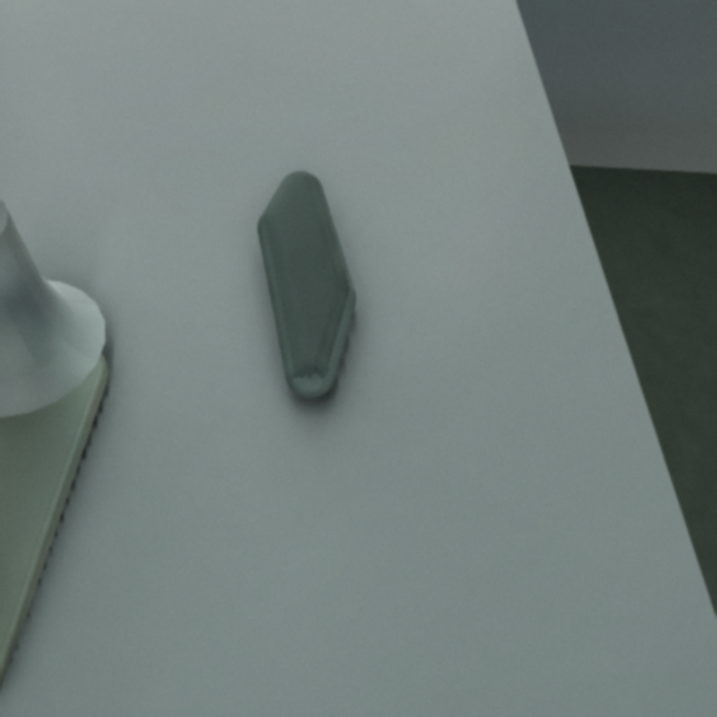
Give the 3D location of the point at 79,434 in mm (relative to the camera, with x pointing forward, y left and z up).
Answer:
(317, 118, -32)

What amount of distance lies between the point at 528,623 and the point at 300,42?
1.255 ft

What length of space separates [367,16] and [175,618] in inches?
16.06

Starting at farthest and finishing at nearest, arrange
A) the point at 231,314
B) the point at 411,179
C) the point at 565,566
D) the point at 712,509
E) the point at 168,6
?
the point at 712,509
the point at 168,6
the point at 411,179
the point at 231,314
the point at 565,566

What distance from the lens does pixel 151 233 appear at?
15.55 inches

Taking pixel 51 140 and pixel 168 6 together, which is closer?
pixel 51 140

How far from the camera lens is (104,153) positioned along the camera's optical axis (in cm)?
42.5

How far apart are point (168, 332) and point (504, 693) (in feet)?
0.711

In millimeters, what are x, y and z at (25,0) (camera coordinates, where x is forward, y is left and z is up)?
(500, 222, 239)

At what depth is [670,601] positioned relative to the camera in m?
0.303

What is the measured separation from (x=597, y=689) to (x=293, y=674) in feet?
0.377

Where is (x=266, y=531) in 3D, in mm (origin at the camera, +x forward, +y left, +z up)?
(310, 38, -72)

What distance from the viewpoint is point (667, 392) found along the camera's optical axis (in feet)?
4.100

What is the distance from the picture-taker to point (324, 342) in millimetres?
339

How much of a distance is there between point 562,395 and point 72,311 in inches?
8.99

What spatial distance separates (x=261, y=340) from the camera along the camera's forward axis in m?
0.361

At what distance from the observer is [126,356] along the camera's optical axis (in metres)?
0.353

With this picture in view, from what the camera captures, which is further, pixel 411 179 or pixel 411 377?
pixel 411 179

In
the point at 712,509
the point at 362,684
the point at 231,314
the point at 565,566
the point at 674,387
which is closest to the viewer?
the point at 362,684

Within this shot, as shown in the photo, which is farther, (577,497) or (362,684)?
(577,497)

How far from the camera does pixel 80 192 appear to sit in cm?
40.8

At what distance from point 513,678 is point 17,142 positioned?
38.0 cm

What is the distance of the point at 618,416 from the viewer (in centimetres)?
34.9
